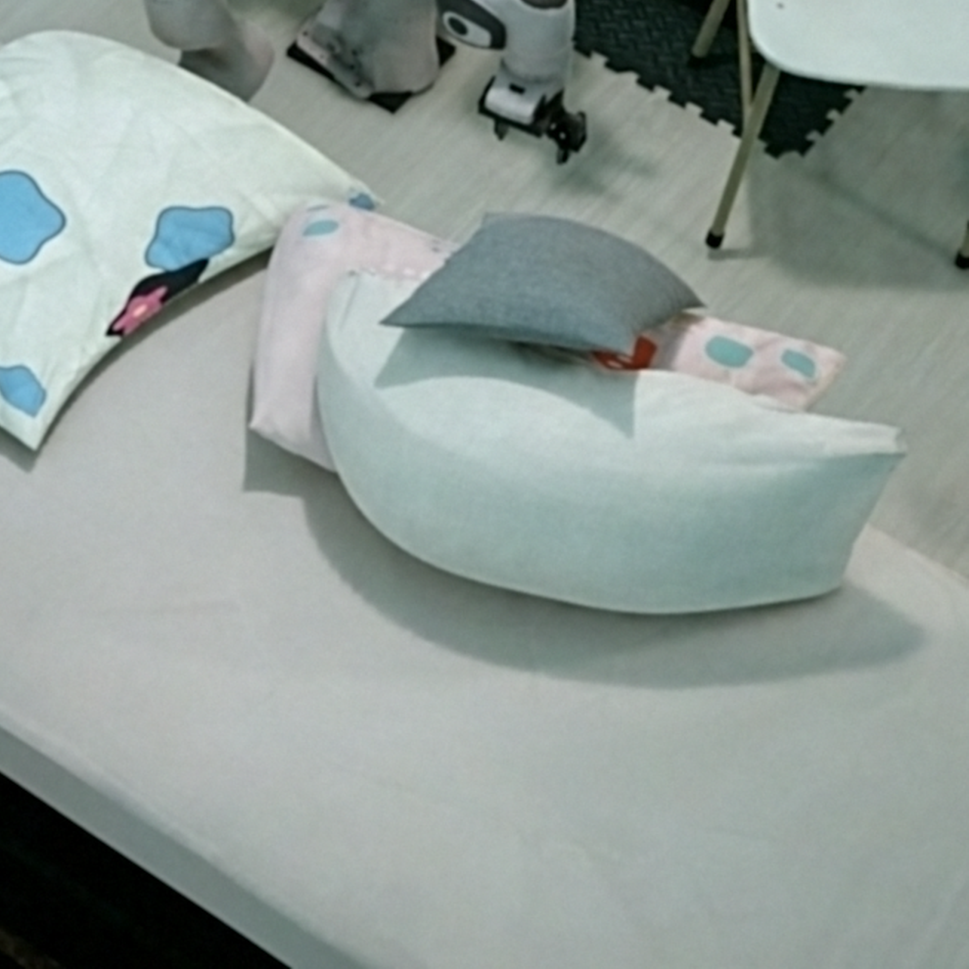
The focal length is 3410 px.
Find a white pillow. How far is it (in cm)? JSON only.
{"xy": [567, 462], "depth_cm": 385.4}
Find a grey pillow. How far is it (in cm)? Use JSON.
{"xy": [497, 287], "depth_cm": 389.3}
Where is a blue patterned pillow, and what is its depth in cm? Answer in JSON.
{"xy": [63, 131], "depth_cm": 433.4}
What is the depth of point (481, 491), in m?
3.872
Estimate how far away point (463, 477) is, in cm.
387.5
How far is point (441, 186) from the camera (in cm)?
509.6
